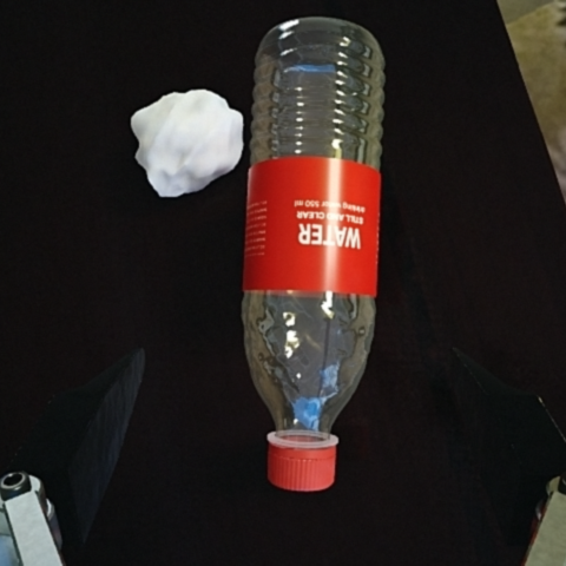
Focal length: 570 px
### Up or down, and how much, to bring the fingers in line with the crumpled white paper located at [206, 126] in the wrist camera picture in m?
up 0.041m

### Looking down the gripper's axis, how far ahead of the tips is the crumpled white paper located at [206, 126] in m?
0.145m

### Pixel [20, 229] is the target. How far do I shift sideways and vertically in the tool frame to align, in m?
left 0.180m, down 0.033m

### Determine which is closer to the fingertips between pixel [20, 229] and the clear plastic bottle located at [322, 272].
the clear plastic bottle located at [322, 272]

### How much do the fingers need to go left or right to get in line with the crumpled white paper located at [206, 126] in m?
left 0.046m

